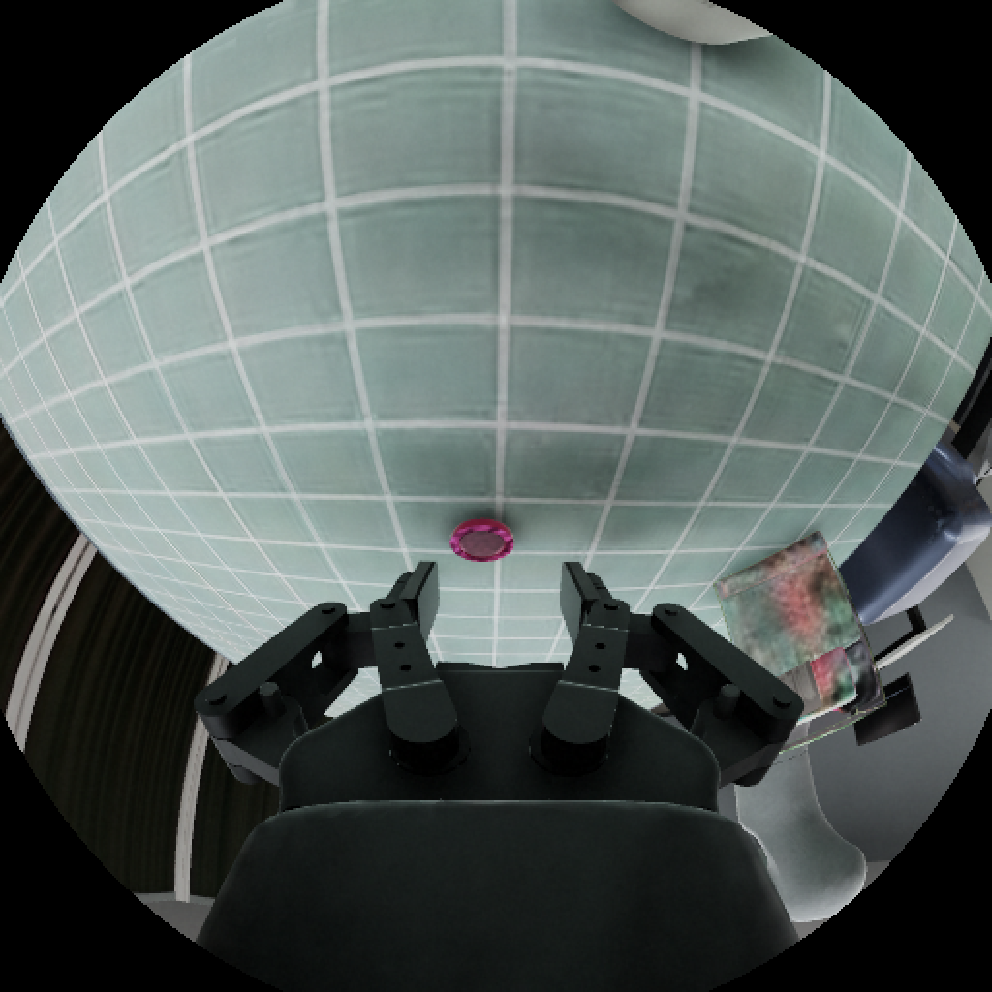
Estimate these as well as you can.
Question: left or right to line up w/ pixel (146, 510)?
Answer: Left.

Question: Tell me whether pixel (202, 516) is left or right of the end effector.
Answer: Left.

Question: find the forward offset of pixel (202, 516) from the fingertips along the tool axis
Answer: 2.5cm.

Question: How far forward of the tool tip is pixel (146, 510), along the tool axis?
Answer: 2.3cm.

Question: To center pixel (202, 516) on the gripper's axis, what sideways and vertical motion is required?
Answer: Left by 17.5cm and up by 2.0cm.

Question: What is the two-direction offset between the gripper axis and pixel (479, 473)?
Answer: Left by 0.8cm and up by 4.6cm.

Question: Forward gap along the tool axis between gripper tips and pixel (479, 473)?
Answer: 0.6cm.

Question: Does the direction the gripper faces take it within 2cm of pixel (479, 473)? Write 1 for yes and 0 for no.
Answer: 0

